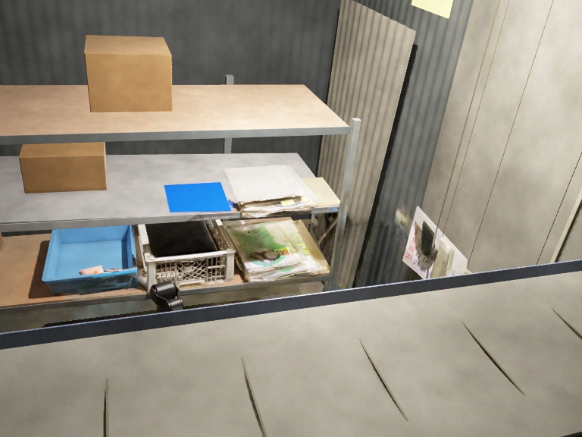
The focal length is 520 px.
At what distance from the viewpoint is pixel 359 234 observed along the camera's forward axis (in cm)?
312.8

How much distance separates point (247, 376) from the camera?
0.89 m

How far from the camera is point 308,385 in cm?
89.6

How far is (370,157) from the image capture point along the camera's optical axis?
9.657 ft

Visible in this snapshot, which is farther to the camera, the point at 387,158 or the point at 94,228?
the point at 387,158

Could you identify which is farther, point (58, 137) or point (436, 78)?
point (436, 78)

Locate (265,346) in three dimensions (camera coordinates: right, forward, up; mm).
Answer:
(-47, 956, -236)

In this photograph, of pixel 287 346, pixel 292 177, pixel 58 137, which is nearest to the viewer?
pixel 287 346

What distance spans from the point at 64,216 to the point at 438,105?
70.36 inches

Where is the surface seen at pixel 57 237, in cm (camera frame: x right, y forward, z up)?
(-99.2, 219.9, -7.9)

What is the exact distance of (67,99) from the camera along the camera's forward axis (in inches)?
74.60

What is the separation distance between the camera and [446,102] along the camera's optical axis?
2.49m

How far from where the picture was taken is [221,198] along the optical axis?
1978 mm

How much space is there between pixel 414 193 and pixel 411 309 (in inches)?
71.86

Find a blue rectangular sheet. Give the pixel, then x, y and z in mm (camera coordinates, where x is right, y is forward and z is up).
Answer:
(189, 198), at (-383, 1955, 76)

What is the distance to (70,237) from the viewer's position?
2227mm

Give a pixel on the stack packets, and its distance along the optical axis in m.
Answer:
(284, 272), 2.079 m

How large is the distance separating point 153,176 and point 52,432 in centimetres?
141.9

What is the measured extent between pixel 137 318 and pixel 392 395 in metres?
0.47

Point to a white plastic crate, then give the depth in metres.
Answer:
(229, 249), 2.019 metres
